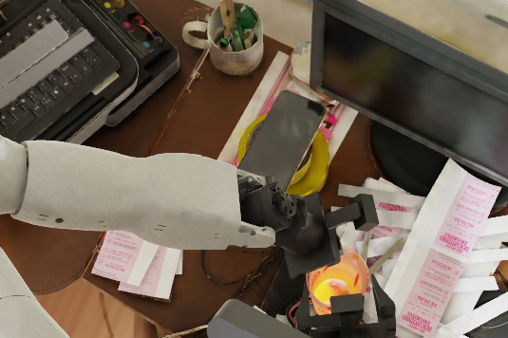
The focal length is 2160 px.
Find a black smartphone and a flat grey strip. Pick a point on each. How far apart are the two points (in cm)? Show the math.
Black smartphone: pixel (287, 120), depth ≈ 309.1 cm
Flat grey strip: pixel (25, 56), depth ≈ 309.2 cm
Offset across the image ≈ 38.6 cm
Depth offset = 309.2 - 309.1 = 0.1 cm
Distance = √(offset across the image² + depth offset²) = √(38.6² + 0.1²) = 38.6 cm
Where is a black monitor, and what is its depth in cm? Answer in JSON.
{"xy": [373, 49], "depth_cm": 295.6}
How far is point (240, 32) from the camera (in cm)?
318.3
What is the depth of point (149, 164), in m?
2.671
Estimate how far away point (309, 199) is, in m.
2.858
